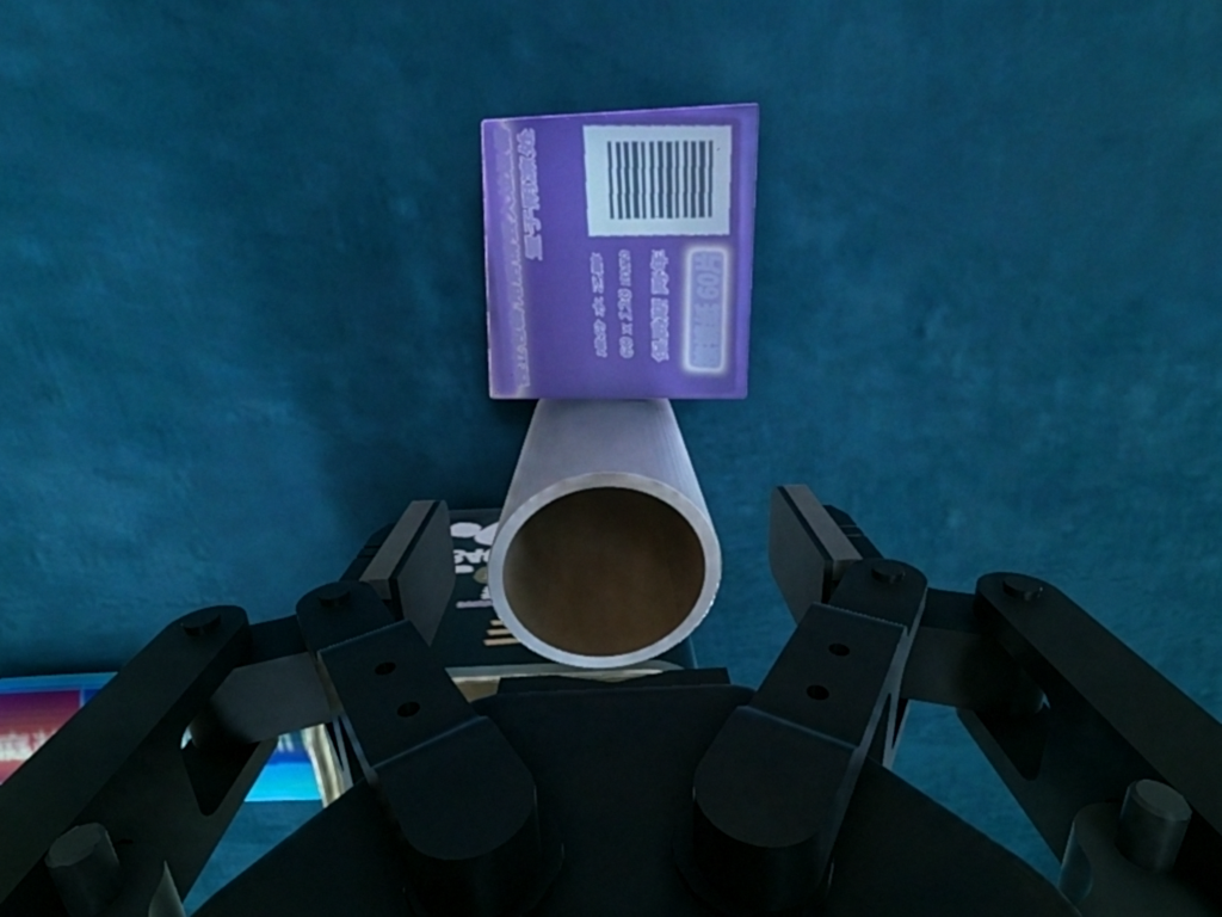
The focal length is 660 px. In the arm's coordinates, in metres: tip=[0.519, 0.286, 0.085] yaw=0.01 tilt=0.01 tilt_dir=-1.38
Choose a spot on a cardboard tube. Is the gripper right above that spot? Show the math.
Cardboard tube: at (597, 580)
Where the gripper would land: (607, 429)
Gap right in the image: about -0.003 m
Gap up in the image: about -0.019 m
Image right, in the arm's axes = (cos(yaw), sin(yaw)) = (cos(0.01), sin(0.01)) = (1.000, 0.010)
Image up, in the arm's axes = (-sin(yaw), cos(yaw)) = (-0.010, 1.000)
Move = gap right * image right + gap up * image up = -0.003 * (1.000, 0.010) + (-0.019) * (-0.010, 1.000) = (-0.003, -0.019) m
Target = tip + move = (0.519, 0.286) + (-0.003, -0.019) = (0.516, 0.267) m
Distance to move = sqrt((-0.003)^2 + (-0.019)^2) = 0.019 m
Lined up (within 0.02 m)? 0.019 < 0.02, so yes
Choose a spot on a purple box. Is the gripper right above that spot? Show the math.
Purple box: at (573, 295)
Where the gripper would land: (607, 429)
Gap right in the image: about -0.006 m
Gap up in the image: about 0.050 m
Image right, in the arm's axes = (cos(yaw), sin(yaw)) = (cos(0.01), sin(0.01)) = (1.000, 0.010)
Image up, in the arm's axes = (-sin(yaw), cos(yaw)) = (-0.010, 1.000)
Move = gap right * image right + gap up * image up = -0.006 * (1.000, 0.010) + 0.050 * (-0.010, 1.000) = (-0.007, 0.050) m
Target = tip + move = (0.519, 0.286) + (-0.007, 0.050) = (0.512, 0.336) m
Distance to move = sqrt((-0.007)^2 + 0.050^2) = 0.050 m
Lined up (within 0.02 m)? 0.050 >= 0.02, so no
